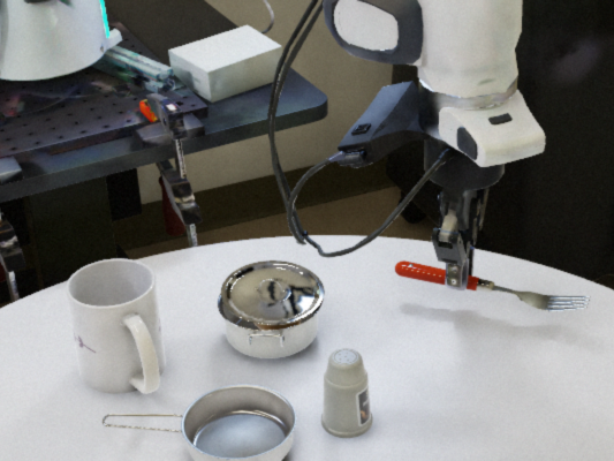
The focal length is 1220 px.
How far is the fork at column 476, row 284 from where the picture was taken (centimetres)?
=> The depth is 120.0 centimeters.
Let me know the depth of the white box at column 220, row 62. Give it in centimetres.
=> 139.0 centimeters or so.
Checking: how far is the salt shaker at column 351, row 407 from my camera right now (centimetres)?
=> Somewhere near 104.5 centimeters.
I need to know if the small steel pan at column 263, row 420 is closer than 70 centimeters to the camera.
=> no
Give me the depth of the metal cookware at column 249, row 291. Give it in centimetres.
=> Roughly 117.3 centimeters from the viewpoint.
